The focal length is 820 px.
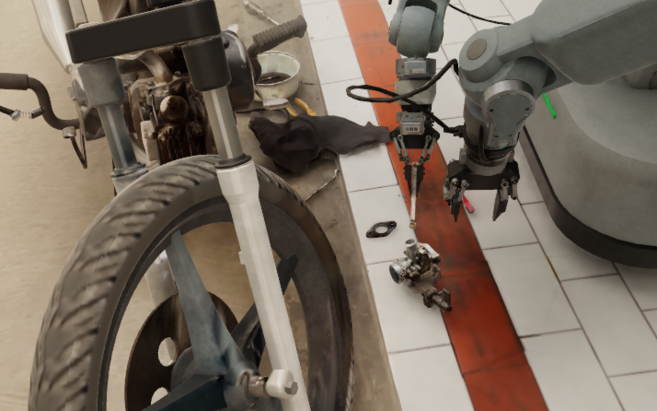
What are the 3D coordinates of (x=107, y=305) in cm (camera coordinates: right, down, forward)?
(-21.0, 9.5, 78.1)

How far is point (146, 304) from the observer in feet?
4.819

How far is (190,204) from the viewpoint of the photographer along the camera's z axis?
0.896 metres

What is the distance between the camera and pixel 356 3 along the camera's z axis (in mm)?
2237

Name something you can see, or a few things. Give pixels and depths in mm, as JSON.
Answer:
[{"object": "dark cloth rag", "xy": [301, 147], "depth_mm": 1727}, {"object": "grey metal carburetor", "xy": [416, 280], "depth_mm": 1334}, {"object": "ribbed rubber footpeg", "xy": [299, 30], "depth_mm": 1508}]

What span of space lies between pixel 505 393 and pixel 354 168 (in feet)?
2.000

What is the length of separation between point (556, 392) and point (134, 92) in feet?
2.537

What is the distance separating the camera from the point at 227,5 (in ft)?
7.687

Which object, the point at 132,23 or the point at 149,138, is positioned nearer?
the point at 132,23

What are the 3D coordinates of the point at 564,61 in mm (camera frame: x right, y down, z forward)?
(243, -148, 848)

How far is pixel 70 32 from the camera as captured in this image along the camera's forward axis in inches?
35.78

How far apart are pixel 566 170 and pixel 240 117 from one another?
2.738 ft

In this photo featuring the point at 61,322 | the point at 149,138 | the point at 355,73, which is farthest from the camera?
the point at 355,73

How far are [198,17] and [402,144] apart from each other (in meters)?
0.749

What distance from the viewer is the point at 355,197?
160.4 cm

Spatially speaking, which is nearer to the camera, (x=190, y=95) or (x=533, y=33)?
(x=533, y=33)

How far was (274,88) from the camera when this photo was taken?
1920mm

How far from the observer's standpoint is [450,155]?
1.688 meters
